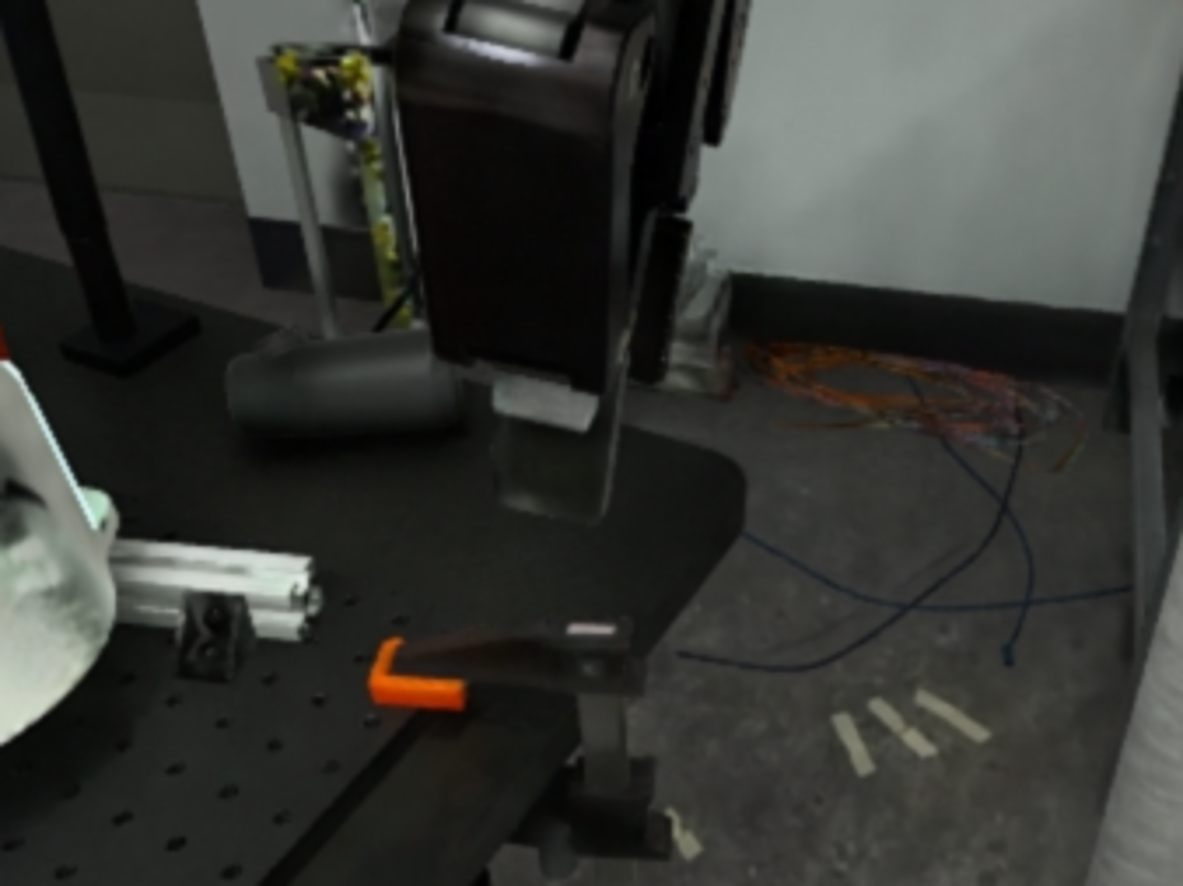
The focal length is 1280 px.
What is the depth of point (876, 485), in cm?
204.6
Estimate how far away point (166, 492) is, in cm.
62.9
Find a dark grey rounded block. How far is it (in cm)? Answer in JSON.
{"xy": [372, 400], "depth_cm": 63.5}
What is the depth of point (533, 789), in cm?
49.5
